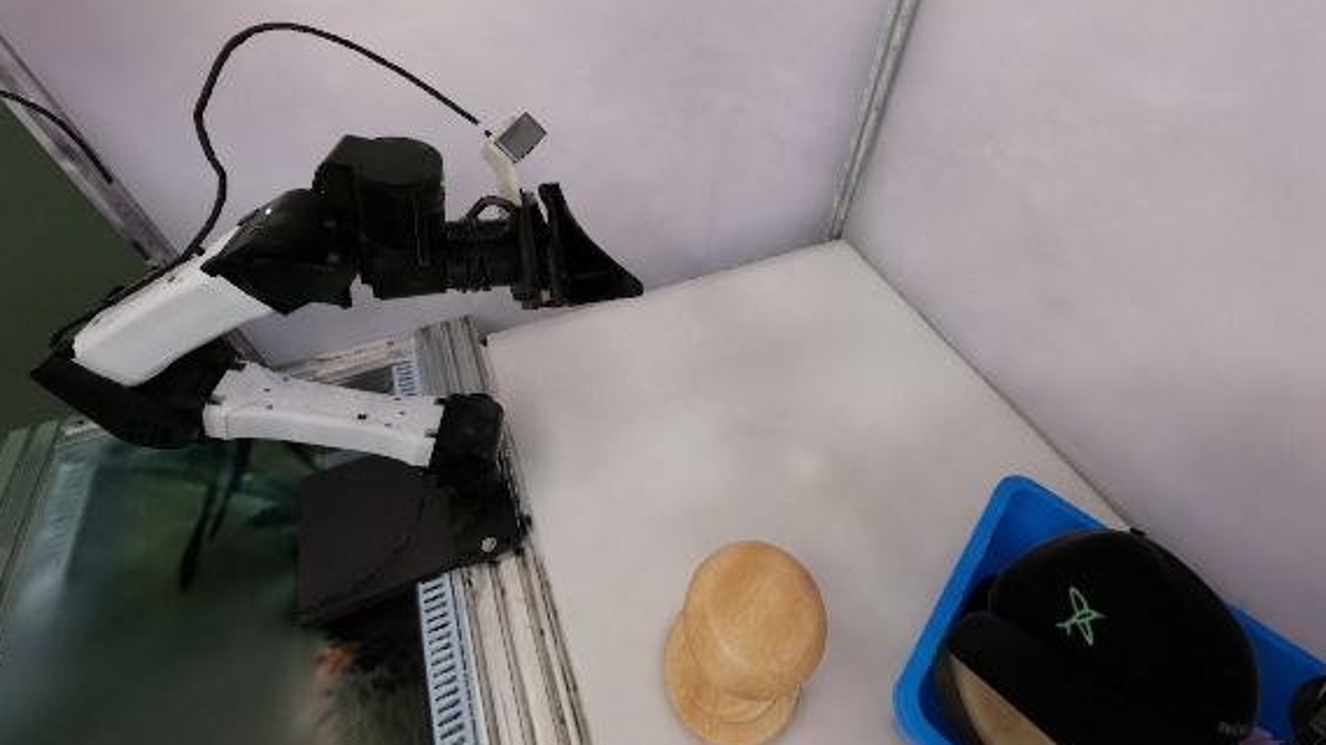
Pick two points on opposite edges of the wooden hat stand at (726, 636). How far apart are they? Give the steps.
Real size ≈ 10.9 cm
Endpoints: (680, 613), (808, 677)
Apparent size = √((808 - 680)² + (677 - 613)²) = 143 px
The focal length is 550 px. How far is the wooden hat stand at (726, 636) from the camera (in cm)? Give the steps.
Distance = focal length × real size / apparent size = 550 × 10.9 / 143 = 41.9 cm
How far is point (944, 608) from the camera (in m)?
0.520
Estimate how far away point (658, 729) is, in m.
0.545
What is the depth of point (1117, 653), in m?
0.442
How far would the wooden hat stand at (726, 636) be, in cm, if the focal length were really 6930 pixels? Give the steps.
Distance = focal length × real size / apparent size = 6930 × 10.9 / 143 = 528.2 cm
